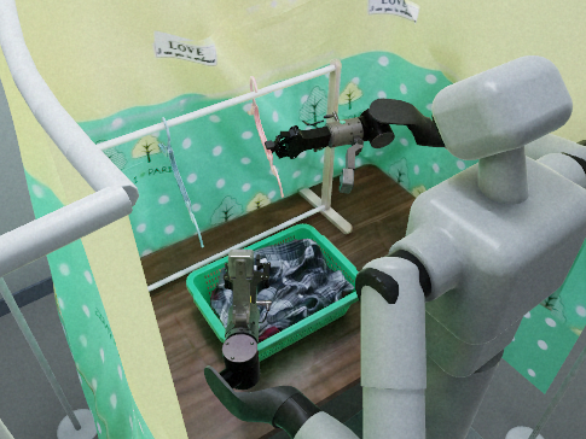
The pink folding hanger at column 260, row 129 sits 1.25 m from the camera.
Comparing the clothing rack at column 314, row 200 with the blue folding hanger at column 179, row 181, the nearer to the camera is the blue folding hanger.
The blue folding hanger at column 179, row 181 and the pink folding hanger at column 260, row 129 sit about 0.22 m from each other.
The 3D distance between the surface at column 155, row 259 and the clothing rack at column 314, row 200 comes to 0.48 m.
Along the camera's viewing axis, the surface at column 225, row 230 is 1.55 m out.
